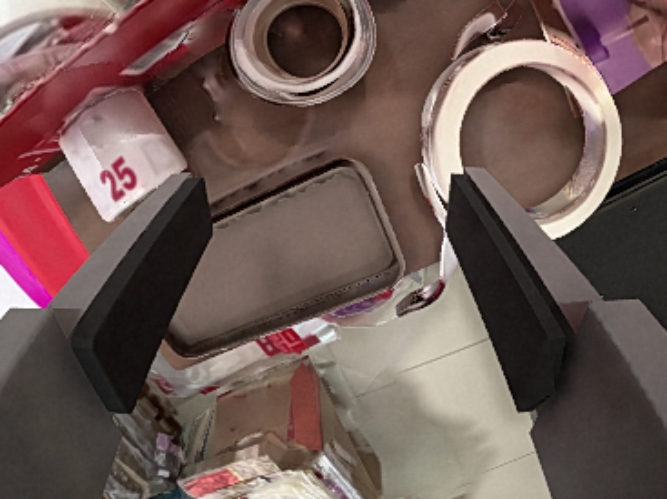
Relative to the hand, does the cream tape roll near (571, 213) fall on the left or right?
right
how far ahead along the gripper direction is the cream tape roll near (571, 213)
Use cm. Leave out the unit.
9.9
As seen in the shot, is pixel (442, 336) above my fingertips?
no
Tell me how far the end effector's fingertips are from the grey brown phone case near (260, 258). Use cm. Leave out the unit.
14.8
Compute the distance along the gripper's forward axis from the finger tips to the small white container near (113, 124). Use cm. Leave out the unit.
8.9
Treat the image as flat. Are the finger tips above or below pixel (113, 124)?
below
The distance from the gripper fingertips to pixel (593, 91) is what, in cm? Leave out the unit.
16.4
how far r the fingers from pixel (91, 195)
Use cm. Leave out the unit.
14.3
